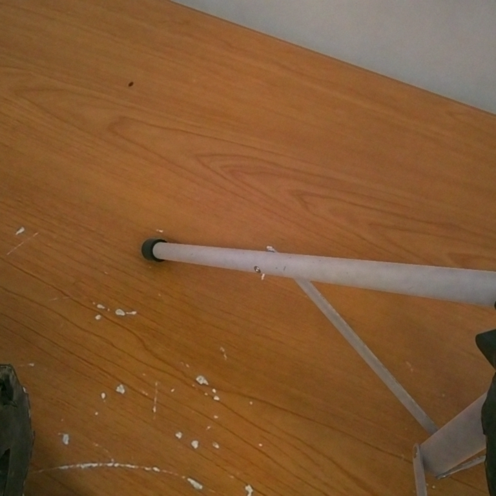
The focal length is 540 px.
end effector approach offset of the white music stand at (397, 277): 0.104 metres
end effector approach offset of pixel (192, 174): 0.368 metres
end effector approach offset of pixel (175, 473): 0.132 metres
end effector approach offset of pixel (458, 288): 0.084 metres
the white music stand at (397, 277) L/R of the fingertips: Right
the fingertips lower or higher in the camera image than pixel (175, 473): Higher
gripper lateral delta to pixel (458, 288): 0.075 metres right
